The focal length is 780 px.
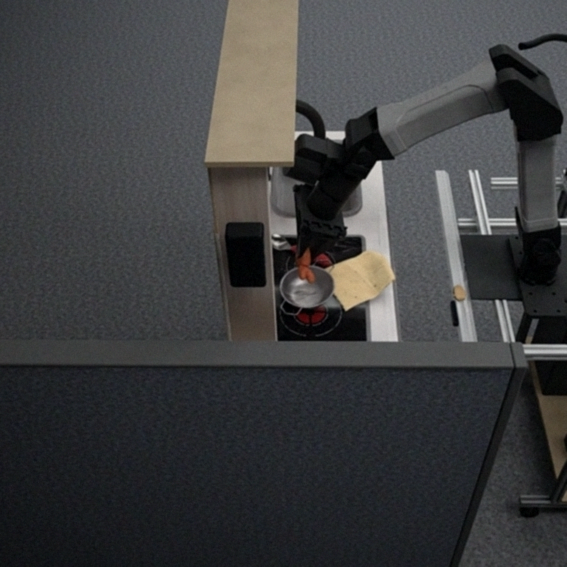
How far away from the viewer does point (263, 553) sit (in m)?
1.524

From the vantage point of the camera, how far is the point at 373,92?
9.599 ft

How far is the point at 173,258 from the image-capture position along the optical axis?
237.0 centimetres

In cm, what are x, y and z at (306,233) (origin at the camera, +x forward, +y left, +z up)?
(128.0, -3.8, 8.2)

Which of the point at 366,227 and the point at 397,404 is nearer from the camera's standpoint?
the point at 397,404

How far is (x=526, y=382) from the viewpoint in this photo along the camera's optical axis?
2.029 metres

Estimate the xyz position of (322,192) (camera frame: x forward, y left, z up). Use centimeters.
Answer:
(125.0, -6.2, 14.6)

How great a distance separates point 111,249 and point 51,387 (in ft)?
4.336

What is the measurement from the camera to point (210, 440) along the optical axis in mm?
1215

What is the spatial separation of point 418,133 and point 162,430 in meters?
0.591

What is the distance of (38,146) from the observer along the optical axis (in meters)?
2.761

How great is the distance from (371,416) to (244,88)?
1.662ft

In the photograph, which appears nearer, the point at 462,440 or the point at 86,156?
the point at 462,440

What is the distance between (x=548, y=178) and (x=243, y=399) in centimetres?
58.0

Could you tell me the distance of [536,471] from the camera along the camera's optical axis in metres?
1.858

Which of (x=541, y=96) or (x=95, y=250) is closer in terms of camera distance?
(x=541, y=96)

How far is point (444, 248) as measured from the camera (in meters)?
2.366
